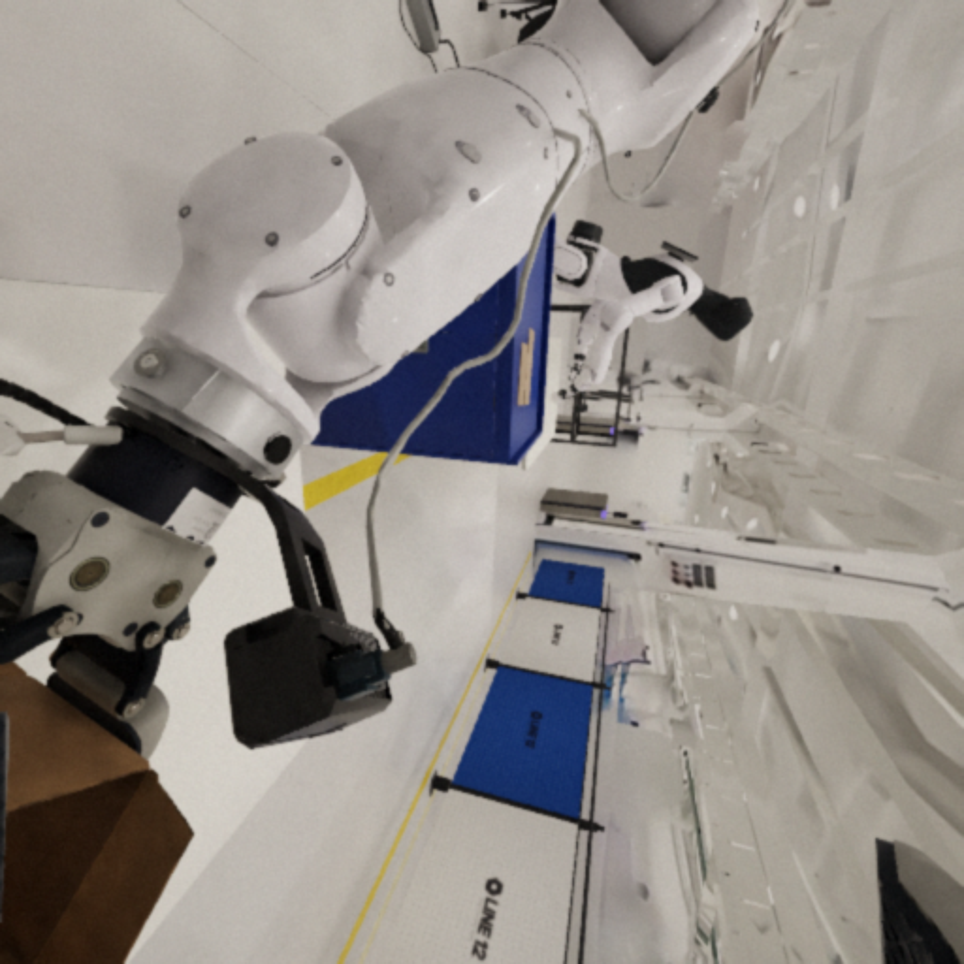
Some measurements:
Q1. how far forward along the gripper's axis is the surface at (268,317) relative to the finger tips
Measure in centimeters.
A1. 12

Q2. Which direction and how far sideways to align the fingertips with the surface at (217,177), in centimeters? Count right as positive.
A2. -10

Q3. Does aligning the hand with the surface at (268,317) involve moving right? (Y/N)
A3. N

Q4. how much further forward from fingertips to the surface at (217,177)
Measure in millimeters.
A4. 107

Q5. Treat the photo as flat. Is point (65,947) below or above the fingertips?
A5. below

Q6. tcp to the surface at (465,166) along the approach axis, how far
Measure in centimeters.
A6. 13

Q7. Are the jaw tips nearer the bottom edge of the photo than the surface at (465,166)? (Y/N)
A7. Y

